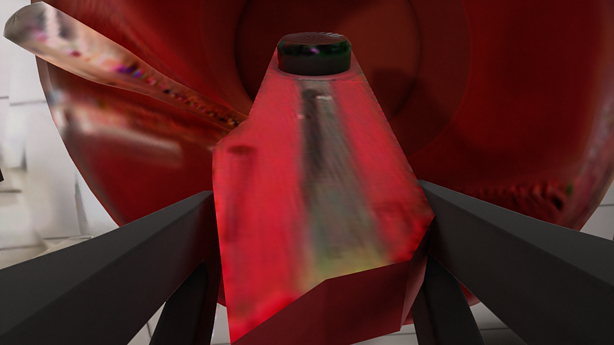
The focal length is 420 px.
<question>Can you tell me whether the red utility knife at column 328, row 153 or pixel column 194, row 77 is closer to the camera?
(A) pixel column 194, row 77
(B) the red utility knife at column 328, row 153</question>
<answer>B</answer>
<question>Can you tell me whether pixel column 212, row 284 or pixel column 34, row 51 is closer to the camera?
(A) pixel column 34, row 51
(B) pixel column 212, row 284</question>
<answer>B</answer>
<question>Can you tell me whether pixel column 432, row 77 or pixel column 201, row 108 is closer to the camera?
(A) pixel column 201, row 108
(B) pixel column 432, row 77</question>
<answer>A</answer>
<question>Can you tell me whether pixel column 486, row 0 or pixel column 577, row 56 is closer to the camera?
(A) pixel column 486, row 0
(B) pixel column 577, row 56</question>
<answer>B</answer>
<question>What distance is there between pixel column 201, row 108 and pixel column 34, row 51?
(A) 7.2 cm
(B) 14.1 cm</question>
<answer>A</answer>
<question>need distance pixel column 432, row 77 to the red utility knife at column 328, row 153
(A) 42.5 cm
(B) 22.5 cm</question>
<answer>B</answer>
